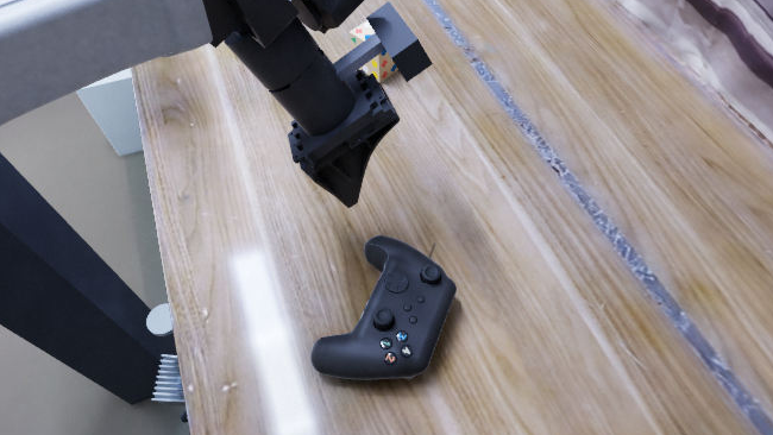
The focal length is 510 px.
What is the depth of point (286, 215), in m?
0.587
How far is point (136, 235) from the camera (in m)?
1.606
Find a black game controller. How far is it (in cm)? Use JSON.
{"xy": [415, 304], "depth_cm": 47.6}
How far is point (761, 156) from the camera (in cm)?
63.8
